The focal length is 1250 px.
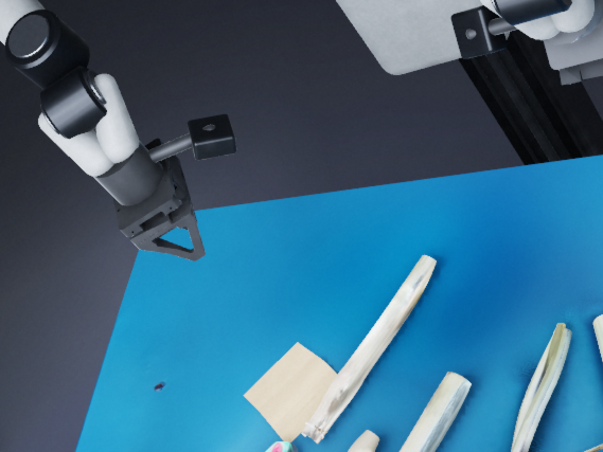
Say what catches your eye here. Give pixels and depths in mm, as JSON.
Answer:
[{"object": "pale bamboo stick", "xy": [371, 351], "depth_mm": 1260}]

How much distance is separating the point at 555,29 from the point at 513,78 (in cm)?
67.7

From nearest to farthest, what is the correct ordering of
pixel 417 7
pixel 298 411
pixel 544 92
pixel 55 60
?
pixel 55 60
pixel 298 411
pixel 417 7
pixel 544 92

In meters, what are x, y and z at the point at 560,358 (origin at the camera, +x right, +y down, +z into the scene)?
(0.236, 0.121, 1.146)

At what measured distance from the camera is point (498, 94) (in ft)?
5.67

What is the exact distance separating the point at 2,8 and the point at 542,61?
0.76 m

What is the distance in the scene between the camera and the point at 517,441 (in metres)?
1.09

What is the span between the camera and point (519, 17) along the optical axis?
984mm

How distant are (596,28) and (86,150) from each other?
485 millimetres

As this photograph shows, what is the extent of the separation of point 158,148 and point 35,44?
153 millimetres

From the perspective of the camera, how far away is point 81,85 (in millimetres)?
1178

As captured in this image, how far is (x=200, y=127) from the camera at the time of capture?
1.23m

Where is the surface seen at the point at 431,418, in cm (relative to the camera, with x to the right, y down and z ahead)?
(12.0, 17.8, 116.0)

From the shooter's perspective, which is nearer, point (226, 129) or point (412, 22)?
point (226, 129)

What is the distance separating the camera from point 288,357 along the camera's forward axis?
1.34m

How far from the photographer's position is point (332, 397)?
1244 mm

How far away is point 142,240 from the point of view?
4.057 ft

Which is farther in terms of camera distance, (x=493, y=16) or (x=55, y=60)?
(x=55, y=60)
